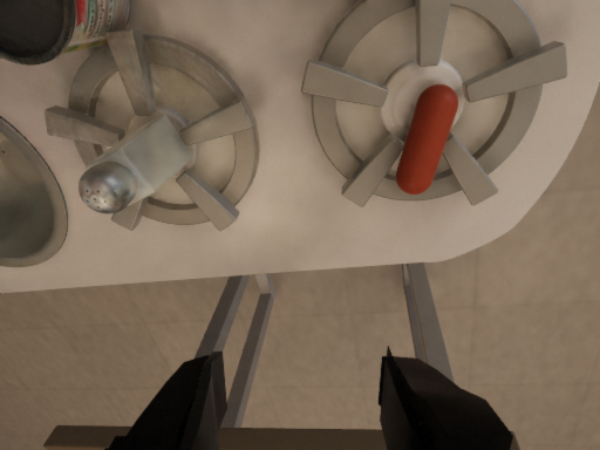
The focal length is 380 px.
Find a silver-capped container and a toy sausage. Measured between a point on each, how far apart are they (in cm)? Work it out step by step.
Silver-capped container: at (168, 155), depth ≈ 22.9 cm
Toy sausage: at (427, 111), depth ≈ 20.1 cm
Difference in the image plane ≈ 14.9 cm
Depth difference = 22.9 - 20.1 = 2.8 cm
Distance = √(difference in the image plane² + depth difference²) = √(14.9² + 2.8²) = 15.2 cm
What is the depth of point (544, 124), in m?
0.229
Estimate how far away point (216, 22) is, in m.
0.221
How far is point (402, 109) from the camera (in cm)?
22.1
